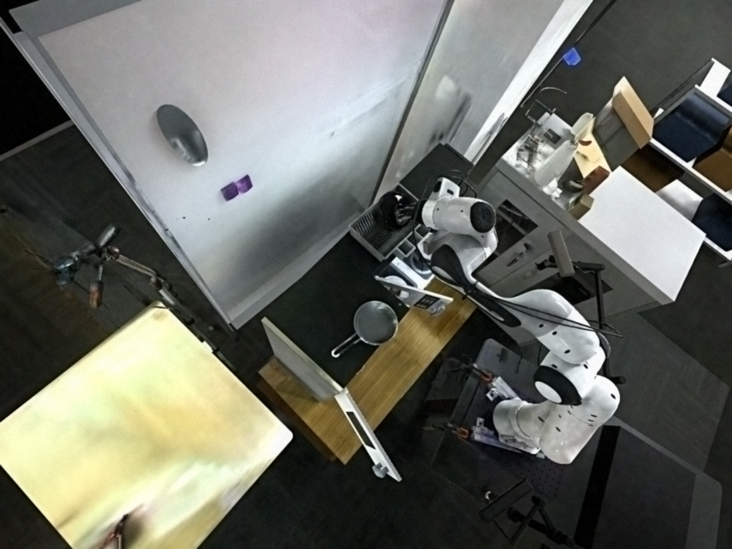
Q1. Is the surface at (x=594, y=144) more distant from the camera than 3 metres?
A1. no

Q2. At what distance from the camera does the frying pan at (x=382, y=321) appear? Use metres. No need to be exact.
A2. 1.0 metres or so.

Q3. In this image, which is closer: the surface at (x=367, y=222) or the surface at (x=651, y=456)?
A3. Going with the surface at (x=367, y=222).

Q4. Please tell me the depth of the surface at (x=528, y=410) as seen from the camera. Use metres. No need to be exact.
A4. I'd say 1.2 metres.

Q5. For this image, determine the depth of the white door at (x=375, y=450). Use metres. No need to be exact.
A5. It's roughly 1.0 metres from the lens.

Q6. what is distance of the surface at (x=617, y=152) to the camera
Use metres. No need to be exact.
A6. It's roughly 1.4 metres from the lens.

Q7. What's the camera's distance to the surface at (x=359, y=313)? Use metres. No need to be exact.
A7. It's about 1.0 metres away.

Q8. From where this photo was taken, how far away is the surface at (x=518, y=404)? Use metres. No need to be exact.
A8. It's roughly 1.3 metres from the lens.

